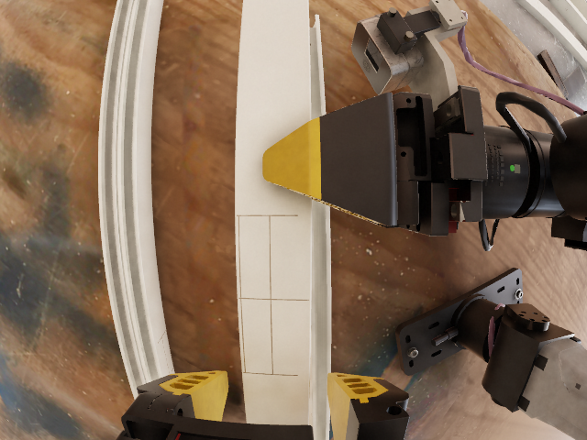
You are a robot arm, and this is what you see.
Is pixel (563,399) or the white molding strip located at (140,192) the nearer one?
pixel (563,399)
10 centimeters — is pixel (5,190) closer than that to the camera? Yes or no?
no
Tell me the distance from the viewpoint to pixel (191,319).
27.4 centimeters
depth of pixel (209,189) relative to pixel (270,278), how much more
11.3 centimeters
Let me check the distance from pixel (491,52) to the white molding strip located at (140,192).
45.6 centimeters
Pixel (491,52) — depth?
30.5 centimeters
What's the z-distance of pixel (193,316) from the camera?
27.4 centimeters
